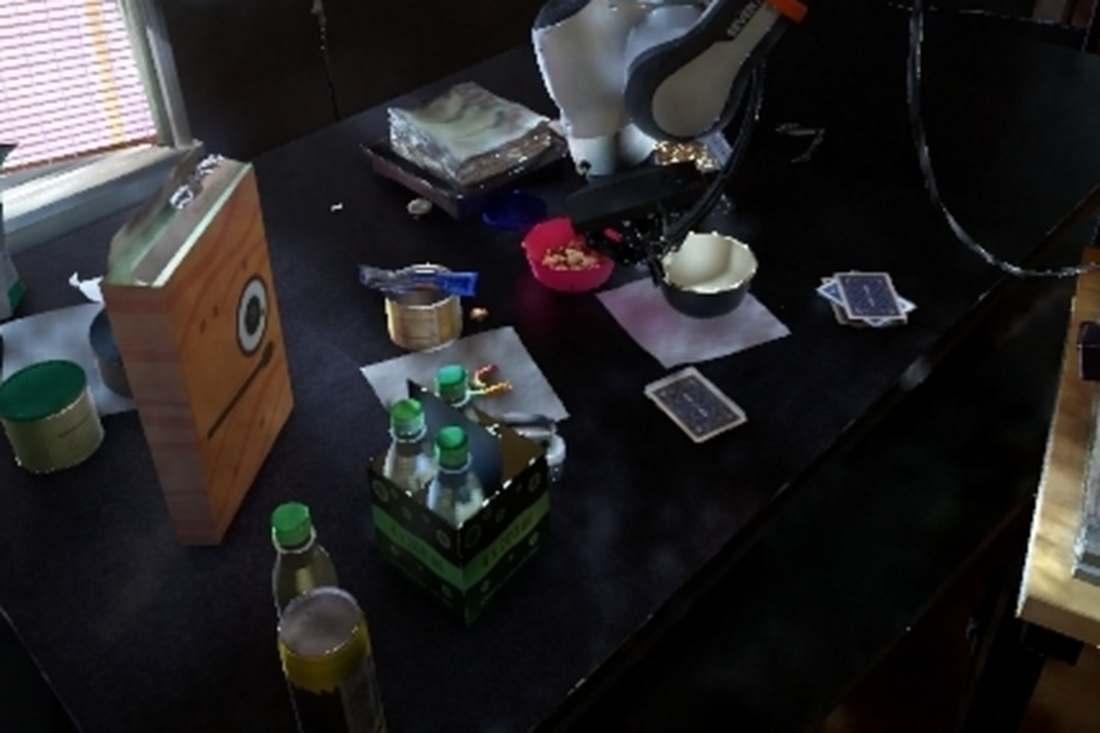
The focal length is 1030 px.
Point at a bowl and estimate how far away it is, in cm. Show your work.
Pixel: (705, 261)
Opposite edges: (668, 304), (748, 246)
Size in the image = sqrt((748 - 668)**2 + (304 - 246)**2) = 99 px
True size ~ 11.6 cm
Depth = focal length * true size / size in the image = 1030 * 11.6 / 99 = 120.7 cm
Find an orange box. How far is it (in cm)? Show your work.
Pixel: (212, 255)
Opposite edges: (167, 175), (227, 527)
Size in the image = sqrt((227 - 167)**2 + (527 - 175)**2) = 357 px
True size ~ 32.9 cm
Depth = focal length * true size / size in the image = 1030 * 32.9 / 357 = 94.9 cm
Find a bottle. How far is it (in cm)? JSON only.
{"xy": [453, 497], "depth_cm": 81.4}
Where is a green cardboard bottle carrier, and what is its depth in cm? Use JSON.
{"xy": [420, 541], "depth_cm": 84.9}
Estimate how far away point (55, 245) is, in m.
1.383
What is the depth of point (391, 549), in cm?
89.3
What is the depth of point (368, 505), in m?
0.973
